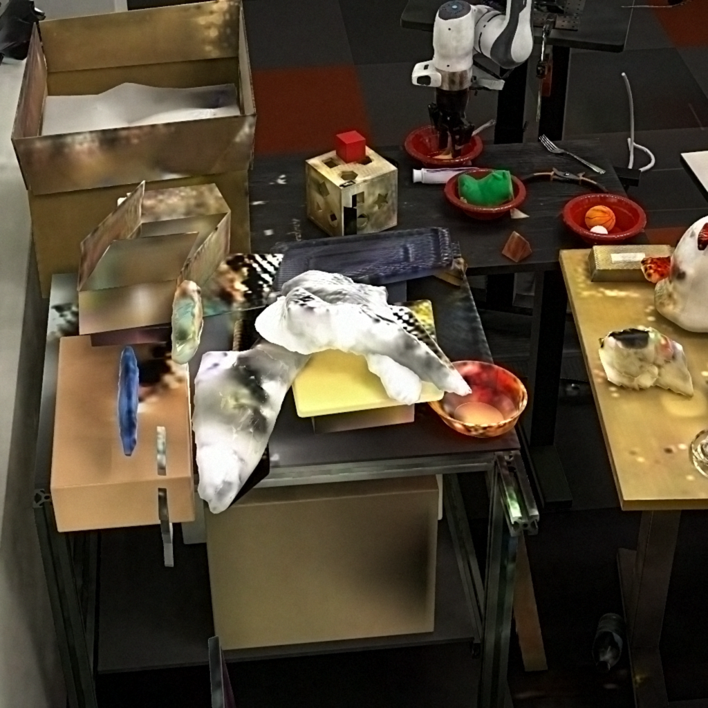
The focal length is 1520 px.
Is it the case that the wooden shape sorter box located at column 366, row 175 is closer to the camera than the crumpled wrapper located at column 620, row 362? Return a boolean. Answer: false
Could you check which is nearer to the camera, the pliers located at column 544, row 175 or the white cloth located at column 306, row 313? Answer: the white cloth
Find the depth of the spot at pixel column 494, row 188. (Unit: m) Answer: approximately 3.29 m
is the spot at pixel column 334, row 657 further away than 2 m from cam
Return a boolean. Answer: true
